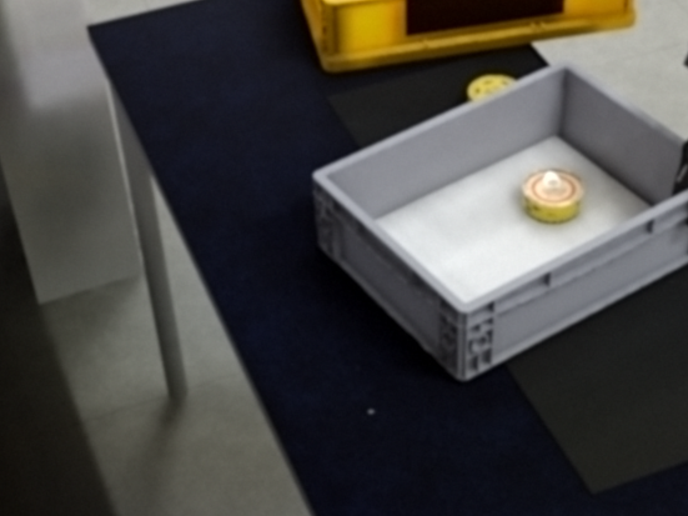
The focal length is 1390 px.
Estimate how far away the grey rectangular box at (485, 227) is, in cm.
165.3
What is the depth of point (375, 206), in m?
1.726
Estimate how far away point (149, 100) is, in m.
1.963
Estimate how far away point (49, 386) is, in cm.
265.3
